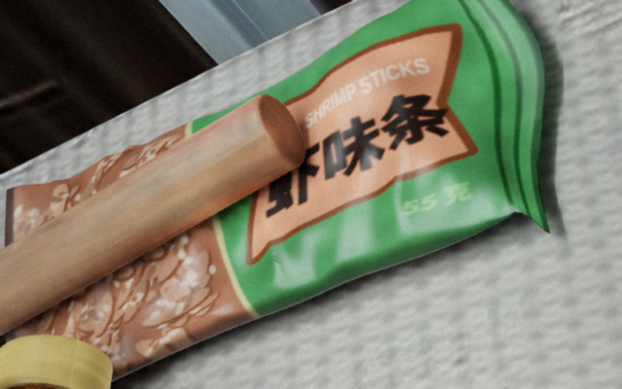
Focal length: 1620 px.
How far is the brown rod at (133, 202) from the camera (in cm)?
51.9
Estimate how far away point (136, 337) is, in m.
0.51
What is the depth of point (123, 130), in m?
0.59
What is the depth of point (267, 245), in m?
0.49
